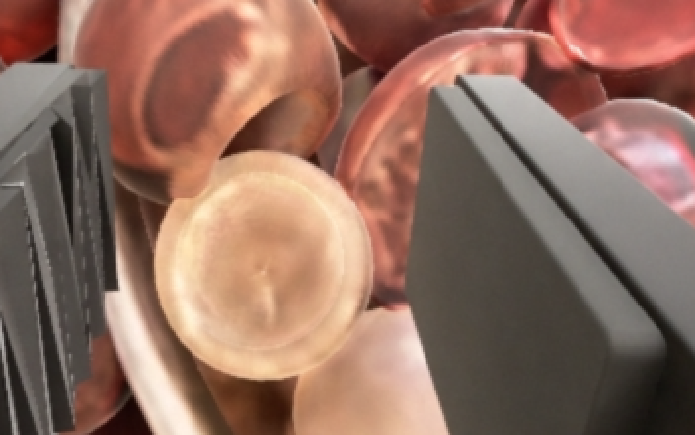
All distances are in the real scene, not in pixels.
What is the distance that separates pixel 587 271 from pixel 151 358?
72mm

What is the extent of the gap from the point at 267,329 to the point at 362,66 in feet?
0.18

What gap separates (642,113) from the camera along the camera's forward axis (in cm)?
9.8

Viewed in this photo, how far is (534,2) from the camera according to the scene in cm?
12.0

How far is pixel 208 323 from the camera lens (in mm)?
98

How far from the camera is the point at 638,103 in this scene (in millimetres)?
100

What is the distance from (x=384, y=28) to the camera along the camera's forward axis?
106 millimetres

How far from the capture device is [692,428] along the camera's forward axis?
0.04 meters

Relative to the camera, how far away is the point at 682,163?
94mm

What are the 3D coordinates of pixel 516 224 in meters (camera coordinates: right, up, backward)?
(0.012, 0.000, -0.052)

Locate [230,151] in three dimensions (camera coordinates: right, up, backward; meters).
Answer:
(-0.019, 0.011, -0.111)

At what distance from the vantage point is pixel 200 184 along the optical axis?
0.10 meters

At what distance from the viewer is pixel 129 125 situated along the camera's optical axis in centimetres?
8.8

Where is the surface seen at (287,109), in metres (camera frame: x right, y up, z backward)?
(-0.010, 0.017, -0.110)
